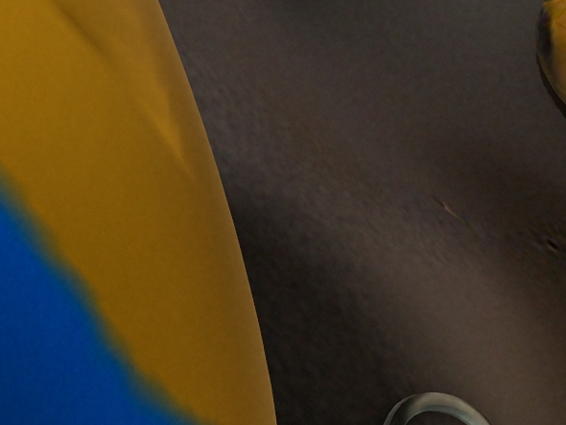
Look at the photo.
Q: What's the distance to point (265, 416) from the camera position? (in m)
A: Around 0.099 meters.
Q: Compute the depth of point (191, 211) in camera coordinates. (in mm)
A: Looks like 84 millimeters.
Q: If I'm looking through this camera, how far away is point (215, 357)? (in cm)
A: Roughly 8.4 centimeters.
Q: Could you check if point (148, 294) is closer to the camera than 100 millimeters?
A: yes
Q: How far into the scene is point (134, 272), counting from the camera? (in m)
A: About 0.072 meters.
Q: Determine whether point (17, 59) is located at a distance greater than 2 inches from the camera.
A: yes
